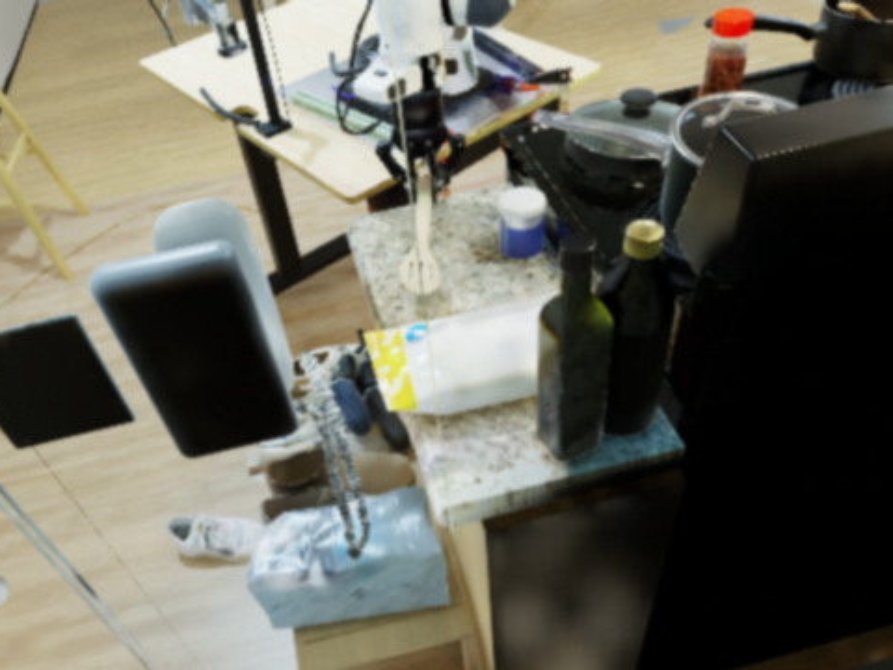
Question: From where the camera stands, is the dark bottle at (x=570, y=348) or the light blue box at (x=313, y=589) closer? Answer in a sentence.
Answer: The dark bottle at (x=570, y=348) and the light blue box at (x=313, y=589) differ in depth, and the closer of them is the dark bottle.

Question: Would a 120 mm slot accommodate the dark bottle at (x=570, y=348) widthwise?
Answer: yes

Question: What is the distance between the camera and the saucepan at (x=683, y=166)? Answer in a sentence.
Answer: The saucepan at (x=683, y=166) has a depth from the camera of 900 mm.

